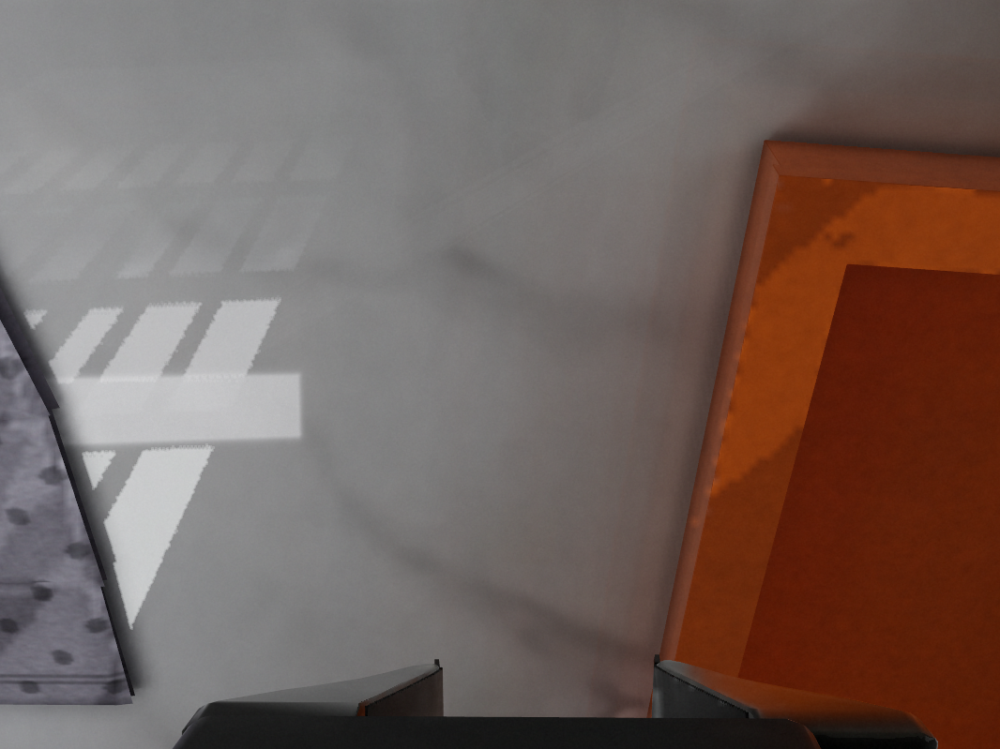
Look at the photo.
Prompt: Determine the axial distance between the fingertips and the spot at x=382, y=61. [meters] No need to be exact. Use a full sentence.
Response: The axial distance from the jaws to the spot at x=382, y=61 is 0.14 m.

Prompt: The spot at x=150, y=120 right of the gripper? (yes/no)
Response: no

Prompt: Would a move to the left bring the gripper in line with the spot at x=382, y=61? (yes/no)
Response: yes

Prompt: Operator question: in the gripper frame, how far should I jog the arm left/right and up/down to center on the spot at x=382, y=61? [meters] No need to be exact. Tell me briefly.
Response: Shift 0.05 m left and 0.13 m up.

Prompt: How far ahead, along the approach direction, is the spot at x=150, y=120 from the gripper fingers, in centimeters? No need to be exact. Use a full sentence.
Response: The axial distance from the jaws to the spot at x=150, y=120 is 15 cm.

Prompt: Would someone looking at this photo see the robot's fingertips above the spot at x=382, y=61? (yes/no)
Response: No.

